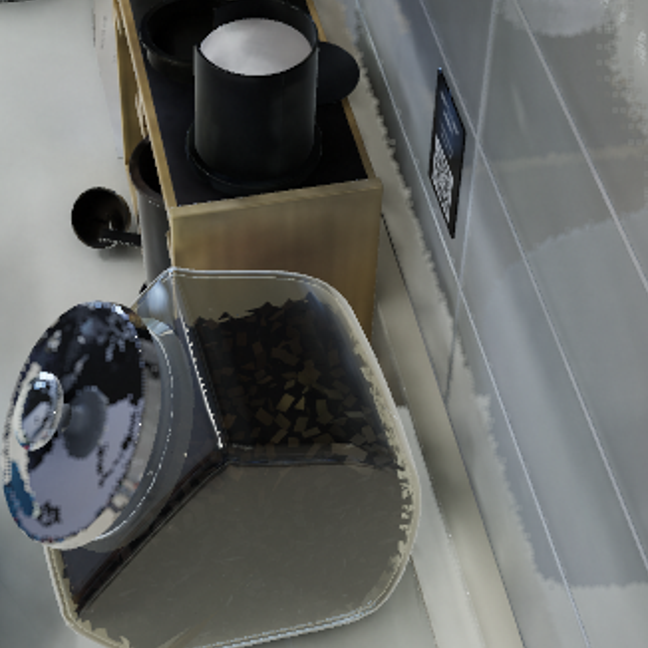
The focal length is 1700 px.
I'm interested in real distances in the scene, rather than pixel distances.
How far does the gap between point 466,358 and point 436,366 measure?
0.074m

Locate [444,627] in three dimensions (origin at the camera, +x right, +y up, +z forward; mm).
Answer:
(65, -165, 945)

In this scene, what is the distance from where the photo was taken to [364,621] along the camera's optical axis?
98.3cm

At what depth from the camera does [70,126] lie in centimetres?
124.9

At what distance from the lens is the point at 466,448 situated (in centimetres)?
92.0

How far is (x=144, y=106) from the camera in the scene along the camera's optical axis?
3.229 ft

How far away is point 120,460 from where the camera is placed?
0.833 meters

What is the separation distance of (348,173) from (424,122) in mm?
61

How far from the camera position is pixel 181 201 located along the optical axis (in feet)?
3.044

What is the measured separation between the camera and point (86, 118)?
125.5 cm

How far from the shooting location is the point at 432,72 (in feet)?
2.857

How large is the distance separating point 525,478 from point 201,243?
0.233 metres

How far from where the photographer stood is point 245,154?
91.2 centimetres

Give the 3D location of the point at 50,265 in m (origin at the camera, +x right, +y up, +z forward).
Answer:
(-0.187, 0.040, 1.156)

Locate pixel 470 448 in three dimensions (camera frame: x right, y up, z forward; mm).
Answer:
(76, -65, 911)
